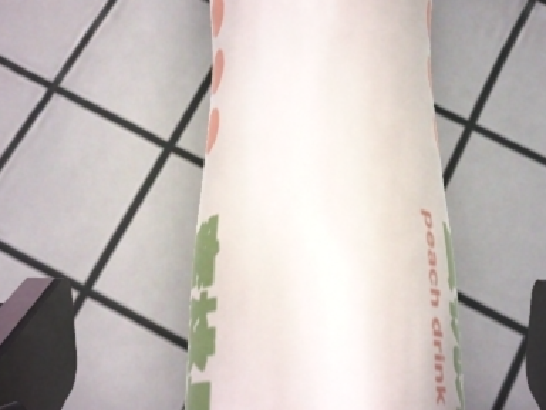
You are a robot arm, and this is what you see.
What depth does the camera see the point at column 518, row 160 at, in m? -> 0.218 m.
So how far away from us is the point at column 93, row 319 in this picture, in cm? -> 21.0 cm.
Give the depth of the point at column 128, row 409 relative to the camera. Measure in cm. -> 20.3 cm.
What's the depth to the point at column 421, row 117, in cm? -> 17.3 cm.
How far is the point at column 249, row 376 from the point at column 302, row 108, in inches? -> 2.2 in.
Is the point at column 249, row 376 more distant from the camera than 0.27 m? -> No.
